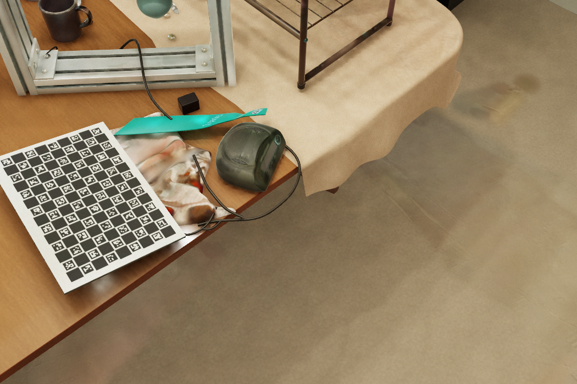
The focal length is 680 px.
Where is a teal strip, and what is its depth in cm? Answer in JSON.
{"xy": [159, 122], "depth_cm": 128.5}
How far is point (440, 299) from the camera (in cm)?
194.8
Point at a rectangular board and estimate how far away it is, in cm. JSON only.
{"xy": [116, 227], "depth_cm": 111.9}
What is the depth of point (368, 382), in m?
1.777
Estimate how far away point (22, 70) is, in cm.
128.1
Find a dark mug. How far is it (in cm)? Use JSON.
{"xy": [61, 8], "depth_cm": 143.7}
